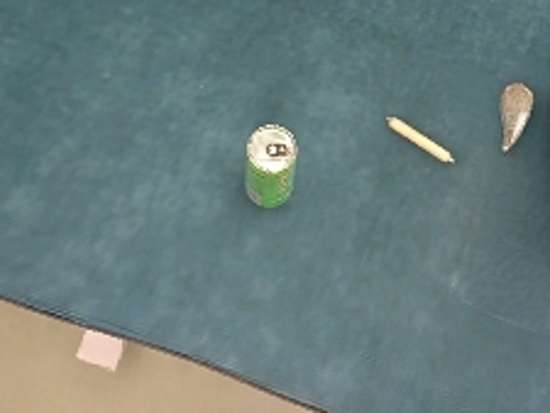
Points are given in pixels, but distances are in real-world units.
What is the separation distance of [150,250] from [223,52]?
0.268 meters

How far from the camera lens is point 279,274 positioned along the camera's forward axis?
5.559 ft

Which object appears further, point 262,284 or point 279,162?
point 262,284

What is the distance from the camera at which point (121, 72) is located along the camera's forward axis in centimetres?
176.0

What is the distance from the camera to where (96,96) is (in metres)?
1.751

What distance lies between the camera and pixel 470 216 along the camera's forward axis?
1.720 metres

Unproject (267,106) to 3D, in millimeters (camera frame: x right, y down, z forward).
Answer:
(-9, -123, 1753)

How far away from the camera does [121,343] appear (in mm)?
2395

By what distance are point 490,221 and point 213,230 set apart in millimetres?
334

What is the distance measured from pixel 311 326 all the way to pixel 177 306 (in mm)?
160

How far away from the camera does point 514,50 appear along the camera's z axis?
5.844 feet

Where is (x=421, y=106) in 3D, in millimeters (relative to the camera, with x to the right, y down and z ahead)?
(181, -124, 1758)

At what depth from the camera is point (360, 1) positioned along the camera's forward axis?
1.795 meters

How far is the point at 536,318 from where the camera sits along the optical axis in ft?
5.535

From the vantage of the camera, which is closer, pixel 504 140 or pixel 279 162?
pixel 279 162

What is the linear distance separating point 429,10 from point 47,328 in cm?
97.4

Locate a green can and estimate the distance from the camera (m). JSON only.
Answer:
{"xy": [272, 157], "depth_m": 1.587}
